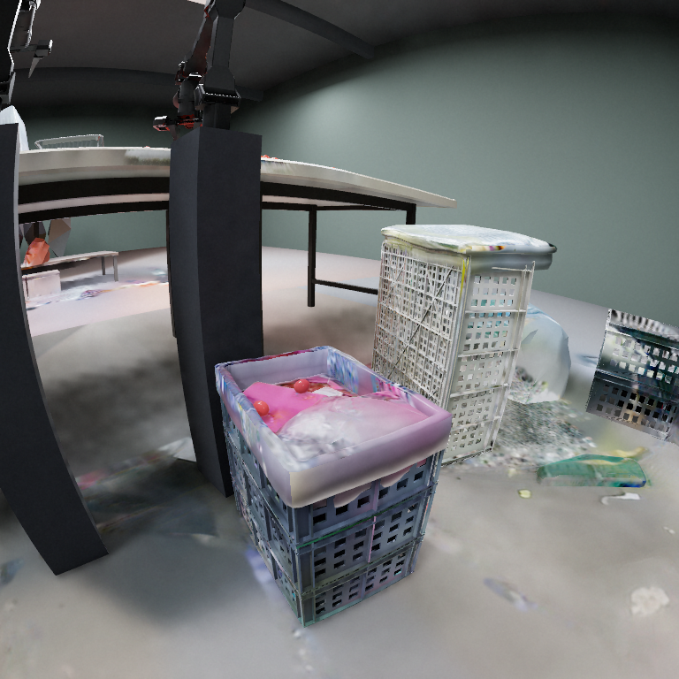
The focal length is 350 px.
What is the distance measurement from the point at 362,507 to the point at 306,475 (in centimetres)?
13.7

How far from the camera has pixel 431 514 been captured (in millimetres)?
745

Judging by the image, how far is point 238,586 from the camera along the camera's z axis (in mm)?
535

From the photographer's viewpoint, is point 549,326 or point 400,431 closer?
point 400,431

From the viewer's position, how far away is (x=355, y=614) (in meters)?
0.496

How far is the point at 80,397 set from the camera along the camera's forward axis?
1.117 meters

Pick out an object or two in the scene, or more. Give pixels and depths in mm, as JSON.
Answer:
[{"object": "crate", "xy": [302, 543], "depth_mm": 391}]

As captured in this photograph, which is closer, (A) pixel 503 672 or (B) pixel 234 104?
(A) pixel 503 672

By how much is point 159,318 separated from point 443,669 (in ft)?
7.722

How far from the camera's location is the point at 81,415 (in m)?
1.007

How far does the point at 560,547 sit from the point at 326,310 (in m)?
2.108

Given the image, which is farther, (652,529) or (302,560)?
(652,529)

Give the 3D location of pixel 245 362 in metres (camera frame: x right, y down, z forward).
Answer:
(-0.177, 0.042, 0.644)

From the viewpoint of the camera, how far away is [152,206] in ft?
5.029

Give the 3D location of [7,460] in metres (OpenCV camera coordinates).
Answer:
(-0.545, 0.198, 0.369)

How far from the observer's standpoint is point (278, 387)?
61.3cm

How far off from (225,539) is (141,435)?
50.9 cm

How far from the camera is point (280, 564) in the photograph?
18.94 inches
